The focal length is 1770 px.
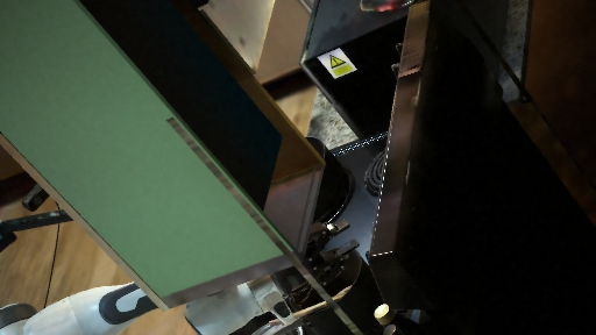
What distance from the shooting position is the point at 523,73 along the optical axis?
13.165 feet

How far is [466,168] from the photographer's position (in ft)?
11.800

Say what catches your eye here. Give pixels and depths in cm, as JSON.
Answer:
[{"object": "cabinet door", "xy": [153, 296], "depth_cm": 305.7}]

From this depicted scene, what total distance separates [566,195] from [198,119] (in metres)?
1.478

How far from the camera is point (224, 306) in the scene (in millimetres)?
3356

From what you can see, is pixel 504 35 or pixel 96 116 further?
pixel 504 35

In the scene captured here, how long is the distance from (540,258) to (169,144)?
128.3cm

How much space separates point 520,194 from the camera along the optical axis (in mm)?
3849

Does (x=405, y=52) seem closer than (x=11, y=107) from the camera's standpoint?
No

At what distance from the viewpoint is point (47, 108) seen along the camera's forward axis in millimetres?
2782

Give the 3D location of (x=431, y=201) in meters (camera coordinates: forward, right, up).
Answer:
(3.423, 0.257, -0.066)

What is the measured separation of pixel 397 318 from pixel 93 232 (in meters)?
0.638

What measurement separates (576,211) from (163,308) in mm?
1352

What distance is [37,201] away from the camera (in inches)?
158.45

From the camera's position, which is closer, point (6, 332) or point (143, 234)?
point (143, 234)

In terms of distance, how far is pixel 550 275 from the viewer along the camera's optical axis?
3.842 metres

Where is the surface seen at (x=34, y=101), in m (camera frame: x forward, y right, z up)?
(2.776, -0.412, 0.103)

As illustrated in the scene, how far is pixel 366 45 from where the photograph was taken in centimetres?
396.2
